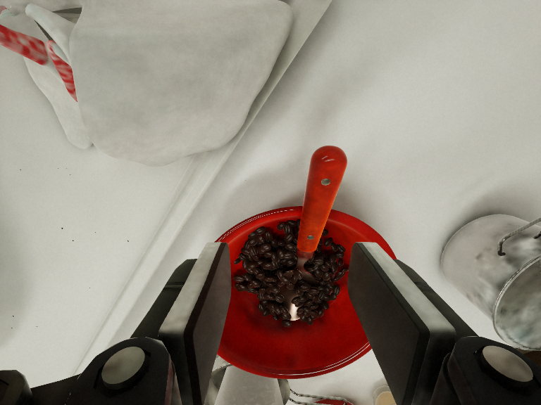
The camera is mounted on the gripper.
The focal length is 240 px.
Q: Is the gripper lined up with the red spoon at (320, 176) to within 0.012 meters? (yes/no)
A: no
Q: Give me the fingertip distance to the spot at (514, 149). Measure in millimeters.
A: The gap between the jaw tips and the spot at (514, 149) is about 252 millimeters.
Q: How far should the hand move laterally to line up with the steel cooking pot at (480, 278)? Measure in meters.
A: The lateral shift required before the jaws line up with the steel cooking pot at (480, 278) is 0.166 meters right.
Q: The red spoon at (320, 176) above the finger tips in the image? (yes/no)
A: Yes.
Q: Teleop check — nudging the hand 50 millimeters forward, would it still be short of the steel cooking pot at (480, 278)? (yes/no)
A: yes
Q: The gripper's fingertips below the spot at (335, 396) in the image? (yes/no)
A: No.
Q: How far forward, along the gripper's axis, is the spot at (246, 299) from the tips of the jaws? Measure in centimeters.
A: In the gripper's forward direction, the gap from the tips to the spot at (246, 299) measures 12.2 centimeters.
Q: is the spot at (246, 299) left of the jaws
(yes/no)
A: yes
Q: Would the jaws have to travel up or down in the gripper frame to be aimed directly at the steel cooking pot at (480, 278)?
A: For pointing at the steel cooking pot at (480, 278), the required vertical shift in gripper coordinates is down.
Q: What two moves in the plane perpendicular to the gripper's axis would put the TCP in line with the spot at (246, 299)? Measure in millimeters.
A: In the end effector's frame, pointing the fingers straight at the spot at (246, 299) calls for a shift of 30 millimeters left and 119 millimeters down.
